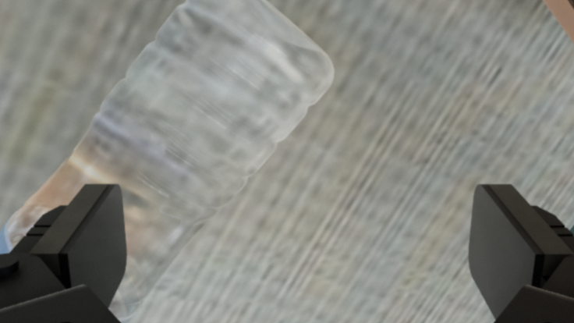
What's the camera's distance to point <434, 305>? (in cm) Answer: 34.9 cm
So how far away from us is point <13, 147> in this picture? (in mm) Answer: 253 mm
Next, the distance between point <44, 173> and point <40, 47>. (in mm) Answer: 51 mm
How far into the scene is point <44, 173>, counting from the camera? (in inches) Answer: 10.3 in
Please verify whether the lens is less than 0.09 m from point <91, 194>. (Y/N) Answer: N
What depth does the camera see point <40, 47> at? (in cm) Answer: 23.9 cm
